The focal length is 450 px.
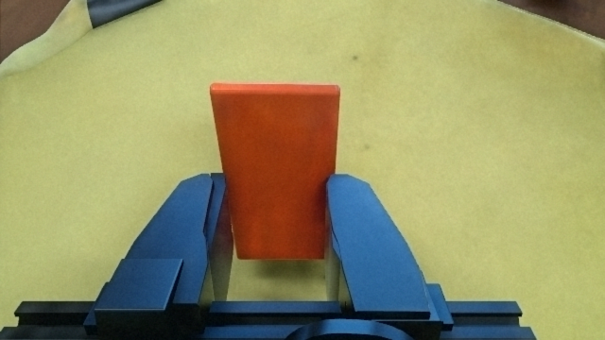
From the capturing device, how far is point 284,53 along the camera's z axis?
0.187 m

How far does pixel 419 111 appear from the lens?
176 millimetres

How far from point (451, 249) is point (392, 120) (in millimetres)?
53

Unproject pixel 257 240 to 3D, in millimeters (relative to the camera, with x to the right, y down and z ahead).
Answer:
(-13, 21, 134)

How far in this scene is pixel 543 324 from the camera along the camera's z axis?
0.142 meters

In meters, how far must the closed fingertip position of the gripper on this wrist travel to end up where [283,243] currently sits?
0.015

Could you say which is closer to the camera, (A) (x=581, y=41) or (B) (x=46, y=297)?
(B) (x=46, y=297)

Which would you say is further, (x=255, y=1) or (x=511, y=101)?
(x=255, y=1)

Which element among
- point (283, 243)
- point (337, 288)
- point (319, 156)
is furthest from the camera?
point (283, 243)

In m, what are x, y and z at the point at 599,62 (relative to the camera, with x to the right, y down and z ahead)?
(0.121, -0.044, 0.183)

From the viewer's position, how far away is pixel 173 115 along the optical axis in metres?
0.172

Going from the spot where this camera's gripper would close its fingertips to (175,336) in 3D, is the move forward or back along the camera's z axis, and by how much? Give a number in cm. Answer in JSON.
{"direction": "back", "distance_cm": 4.4}

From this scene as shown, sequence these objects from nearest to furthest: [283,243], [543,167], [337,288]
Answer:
[337,288], [283,243], [543,167]

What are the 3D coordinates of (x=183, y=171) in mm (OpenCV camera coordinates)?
(-43, 1, 162)

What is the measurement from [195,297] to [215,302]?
11 mm

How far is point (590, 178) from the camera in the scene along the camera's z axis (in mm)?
165

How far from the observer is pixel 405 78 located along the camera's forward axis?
183mm

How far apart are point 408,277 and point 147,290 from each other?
0.046 metres

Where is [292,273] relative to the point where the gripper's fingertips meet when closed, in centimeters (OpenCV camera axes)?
(0.3, 2.3, 2.3)

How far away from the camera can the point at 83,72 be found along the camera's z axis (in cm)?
18.1

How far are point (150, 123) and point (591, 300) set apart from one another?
0.165 m

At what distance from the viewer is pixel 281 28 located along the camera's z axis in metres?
0.193

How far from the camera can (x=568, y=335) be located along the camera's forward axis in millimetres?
141

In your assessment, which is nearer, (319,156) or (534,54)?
(319,156)

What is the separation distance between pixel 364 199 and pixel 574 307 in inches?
3.60

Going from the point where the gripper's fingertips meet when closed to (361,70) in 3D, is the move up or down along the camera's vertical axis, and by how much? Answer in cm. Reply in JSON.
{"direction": "up", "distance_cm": 5.2}

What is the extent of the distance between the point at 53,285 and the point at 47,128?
0.198ft
